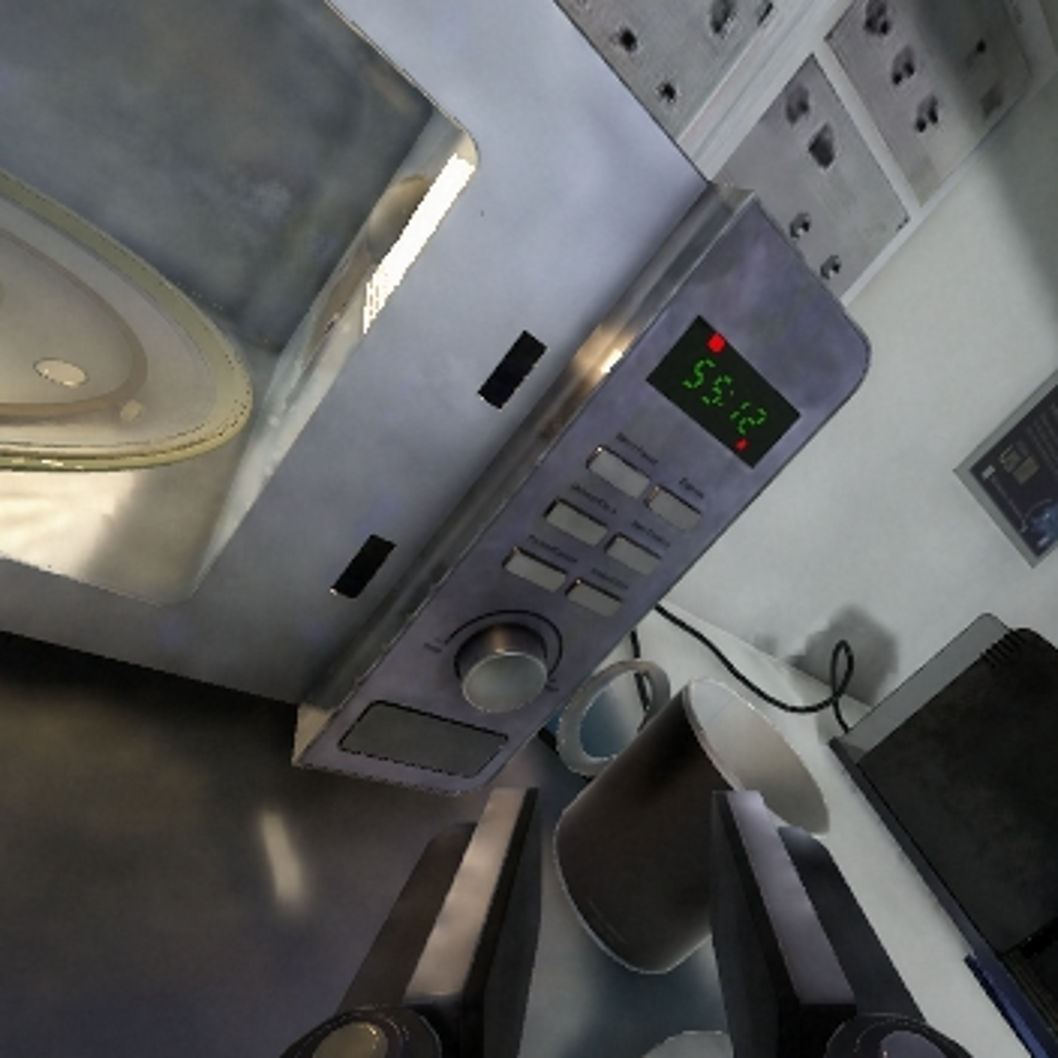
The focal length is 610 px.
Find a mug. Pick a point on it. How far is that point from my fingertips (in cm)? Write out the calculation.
Where the fingertips would meet: at (625, 859), depth ≈ 8.7 cm
Mug: at (632, 867), depth ≈ 25.9 cm
Ahead = object depth − fingertip depth = 25.9 − 8.7 = 17.2 cm
Right of the fingertips ≈ 0.5 cm
Down from the fingertips ≈ 9.9 cm
Total distance = √(ahead² + right² + down²) = √(17.2² + 0.5² + 9.9²) = 19.9 cm
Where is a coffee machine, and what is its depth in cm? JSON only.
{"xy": [1047, 743], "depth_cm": 55.2}
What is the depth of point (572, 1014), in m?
0.23
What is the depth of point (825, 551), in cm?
74.6
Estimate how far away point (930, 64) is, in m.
0.47
